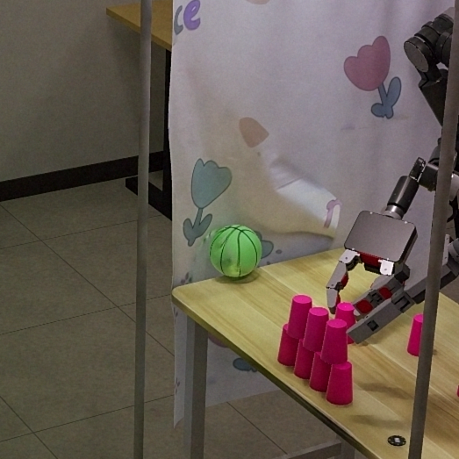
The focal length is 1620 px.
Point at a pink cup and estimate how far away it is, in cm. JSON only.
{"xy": [341, 390], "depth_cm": 349.0}
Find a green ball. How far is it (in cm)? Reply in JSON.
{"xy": [237, 254], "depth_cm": 397.3}
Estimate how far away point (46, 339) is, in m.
5.285
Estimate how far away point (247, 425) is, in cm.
483.6
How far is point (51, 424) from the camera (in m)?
4.812
